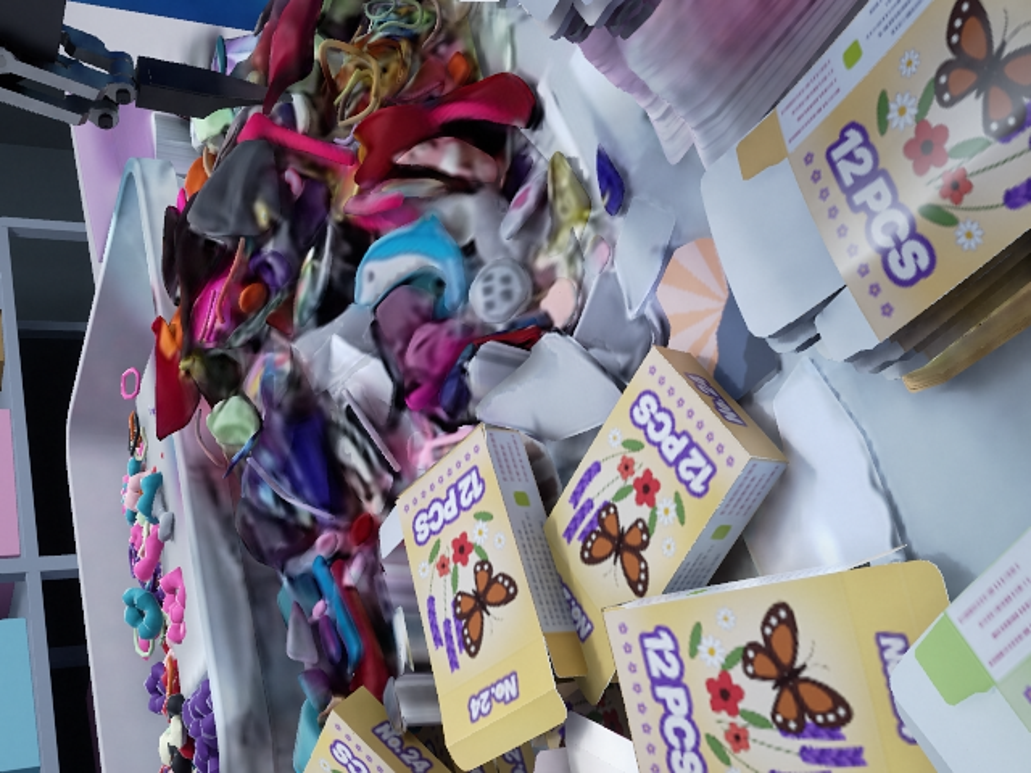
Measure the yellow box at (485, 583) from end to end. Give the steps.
True size ≈ 12.0 cm
Opposite edges: (452, 447), (525, 742)
Size in pixels = √((525 − 452)² + (742 − 447)²) = 304 px
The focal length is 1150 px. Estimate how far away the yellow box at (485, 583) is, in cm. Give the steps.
Distance from the camera = focal length × true size ÷ size in pixels = 1150 × 12.0 ÷ 304 = 45.4 cm
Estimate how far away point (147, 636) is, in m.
0.937
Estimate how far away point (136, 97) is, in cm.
44.0
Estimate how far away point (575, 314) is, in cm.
50.0
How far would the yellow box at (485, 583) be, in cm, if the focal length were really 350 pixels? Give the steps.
Distance from the camera = focal length × true size ÷ size in pixels = 350 × 12.0 ÷ 304 = 13.8 cm
